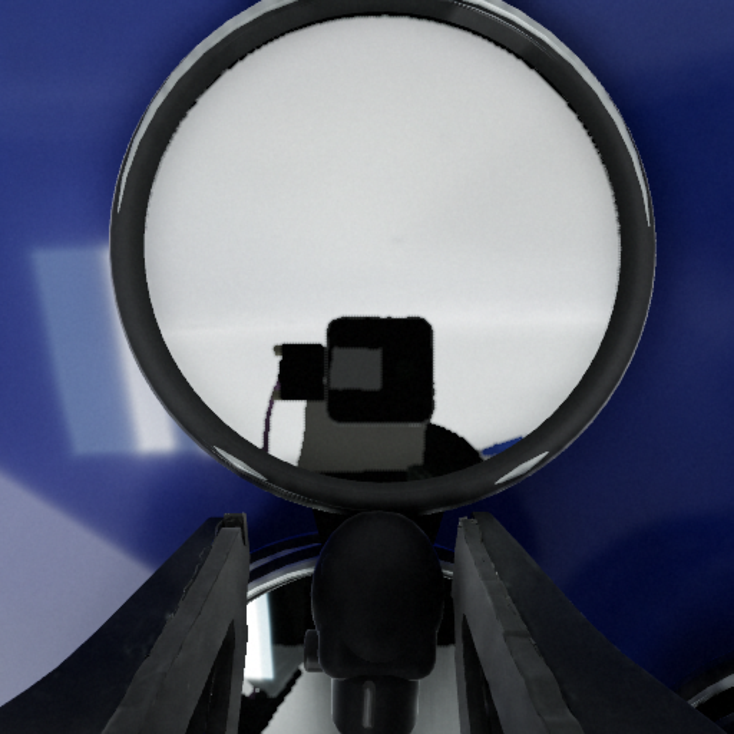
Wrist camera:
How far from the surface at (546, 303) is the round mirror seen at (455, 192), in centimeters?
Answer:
Around 2.1 centimeters.
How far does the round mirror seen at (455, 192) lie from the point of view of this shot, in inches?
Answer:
4.0 inches or so.
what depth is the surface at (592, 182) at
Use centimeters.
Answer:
Its depth is about 10.4 centimeters.
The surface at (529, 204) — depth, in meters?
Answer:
0.103 meters from the camera.
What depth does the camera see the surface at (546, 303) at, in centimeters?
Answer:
Estimated at 10.2 centimeters.
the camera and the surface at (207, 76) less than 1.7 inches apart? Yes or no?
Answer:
No.
